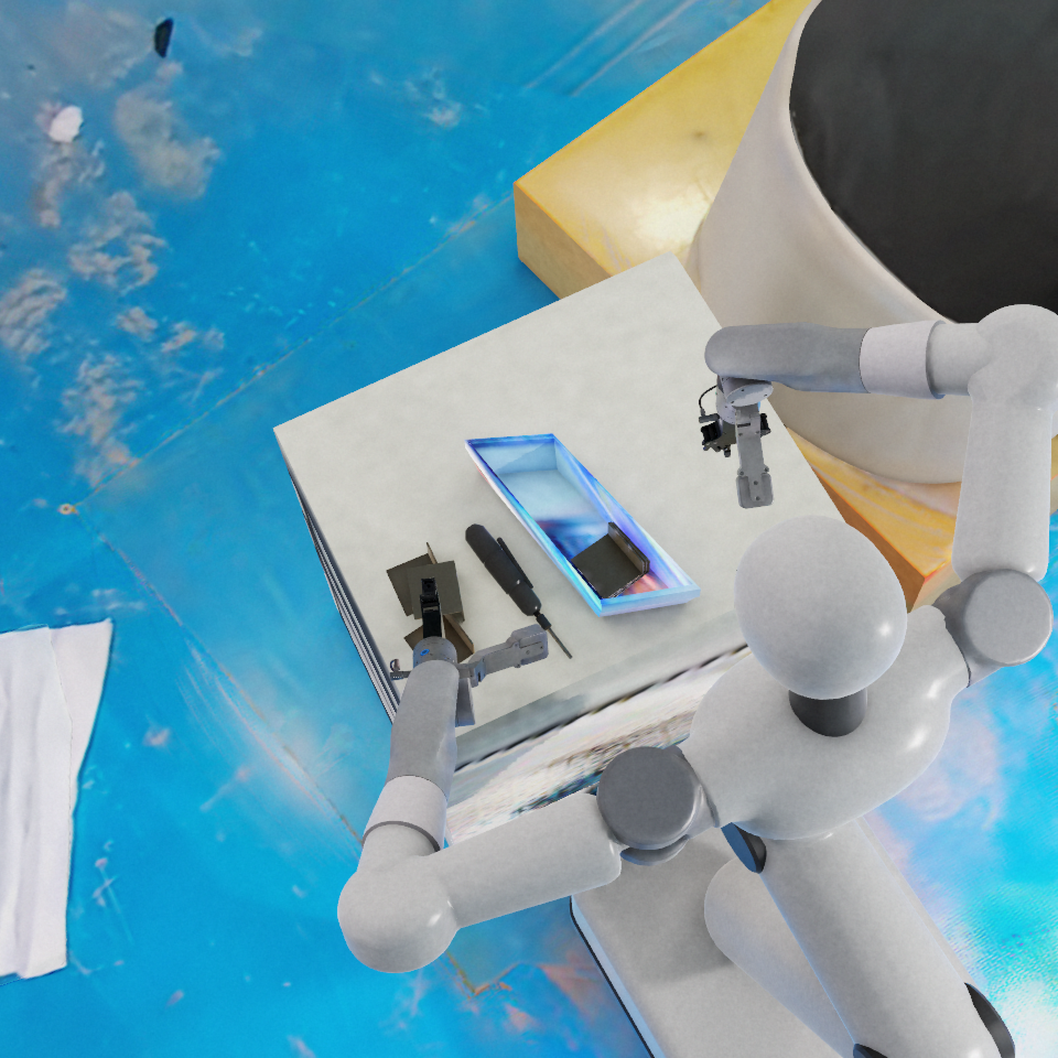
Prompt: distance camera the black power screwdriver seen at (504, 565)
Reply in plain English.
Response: Maybe 248 cm.

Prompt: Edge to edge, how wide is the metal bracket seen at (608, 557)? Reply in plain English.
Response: Close to 8 cm.

